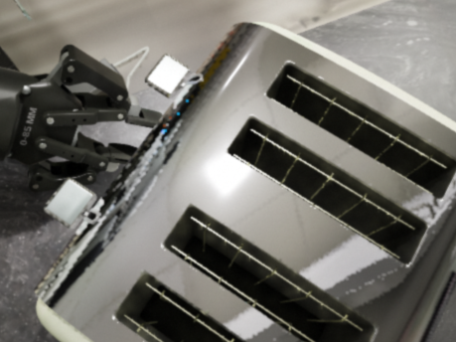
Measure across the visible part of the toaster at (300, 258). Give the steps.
True size: about 21.7 cm
Edge pixels: (120, 172), (438, 324)
Apparent size = sqrt((438 - 120)^2 + (324 - 172)^2) = 352 px
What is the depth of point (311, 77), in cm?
33.0
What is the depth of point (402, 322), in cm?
28.0
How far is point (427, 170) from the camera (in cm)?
34.4
